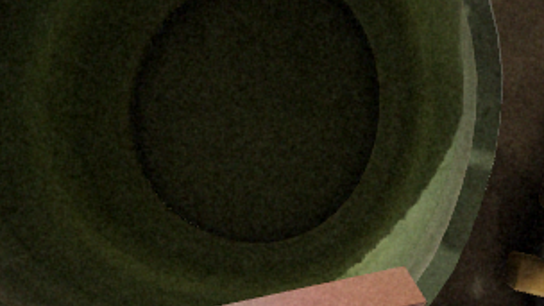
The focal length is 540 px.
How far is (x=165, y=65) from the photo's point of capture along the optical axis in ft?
0.963

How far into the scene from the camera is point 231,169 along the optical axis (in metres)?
0.297

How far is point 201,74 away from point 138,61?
0.033 m

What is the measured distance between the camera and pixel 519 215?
0.989ft

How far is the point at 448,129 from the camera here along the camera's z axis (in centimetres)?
16.5

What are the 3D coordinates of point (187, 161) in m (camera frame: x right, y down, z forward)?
(-0.047, 0.005, 0.297)

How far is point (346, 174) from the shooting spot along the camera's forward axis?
28.9 centimetres

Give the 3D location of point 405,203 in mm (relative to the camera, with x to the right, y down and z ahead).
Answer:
(44, 17, 180)

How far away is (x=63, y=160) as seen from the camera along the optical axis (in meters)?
0.212

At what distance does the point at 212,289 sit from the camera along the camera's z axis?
198mm

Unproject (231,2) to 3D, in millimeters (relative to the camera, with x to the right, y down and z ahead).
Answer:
(-21, -78, 289)

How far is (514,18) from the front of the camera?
298 mm

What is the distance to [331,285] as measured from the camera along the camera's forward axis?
3.02 inches
